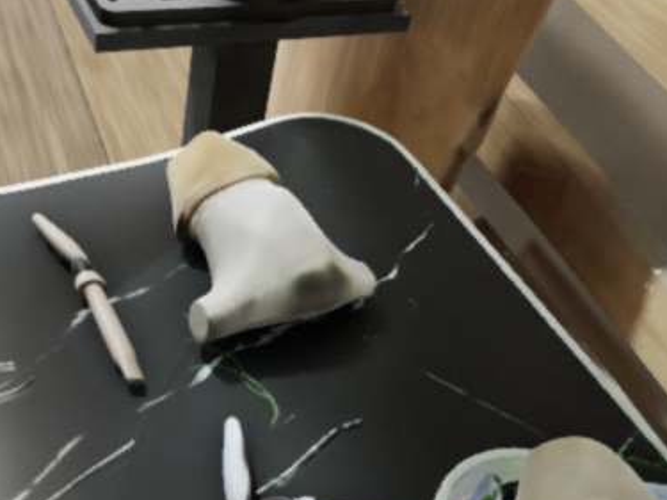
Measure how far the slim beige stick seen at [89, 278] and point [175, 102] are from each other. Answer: Straight-line distance, the slim beige stick seen at [89, 278] to point [175, 102]: 78.2 cm.
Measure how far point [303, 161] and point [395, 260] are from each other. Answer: Straight-line distance, point [303, 161] to point [395, 260]: 8.0 cm.
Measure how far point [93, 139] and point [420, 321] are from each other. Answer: Straight-line distance, point [93, 139] to point [420, 321]: 71.1 cm.
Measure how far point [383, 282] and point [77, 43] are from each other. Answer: Straight-line distance, point [383, 282] to point [77, 43]: 88.8 cm.
